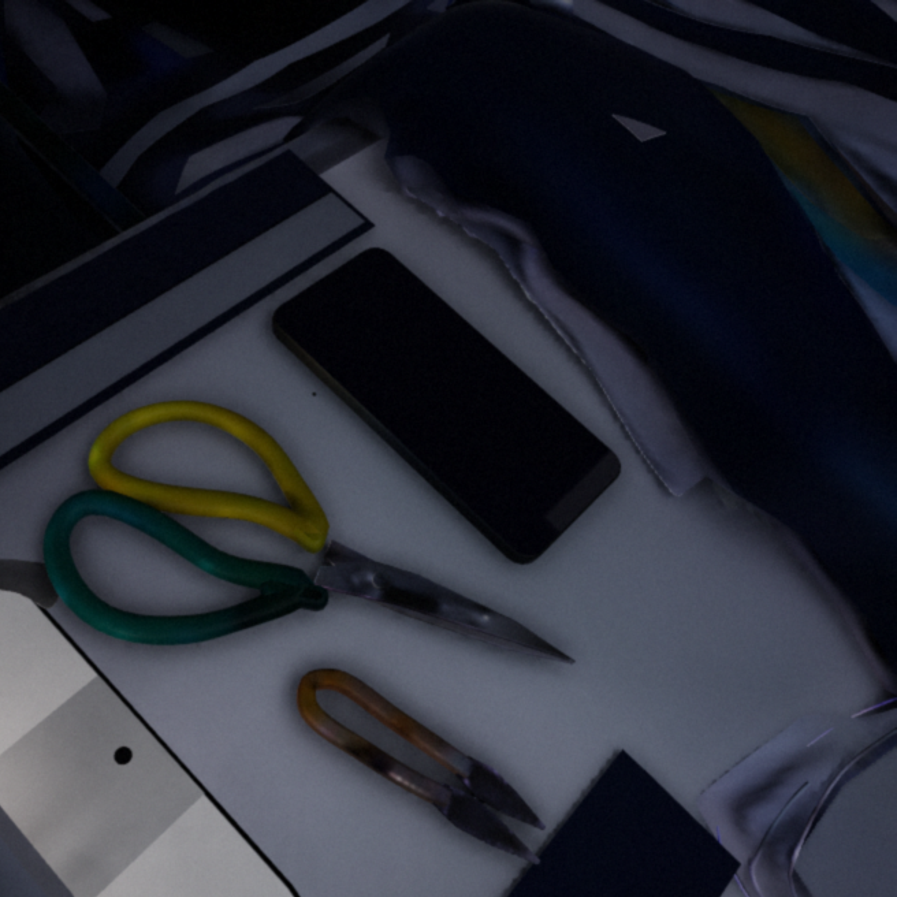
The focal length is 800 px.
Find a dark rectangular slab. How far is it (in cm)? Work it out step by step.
Position in the image: (442, 402)
Endpoints: (321, 277), (575, 519)
Size in the image = √((575 - 321)² + (519 - 277)²) = 351 px
Physical size ≈ 16.0 cm
Distance from the camera = focal length × physical size / size in the image = 800 × 16.0 / 351 = 36.5 cm
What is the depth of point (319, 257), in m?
0.39
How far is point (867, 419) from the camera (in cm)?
37.5
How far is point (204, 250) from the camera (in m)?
0.38
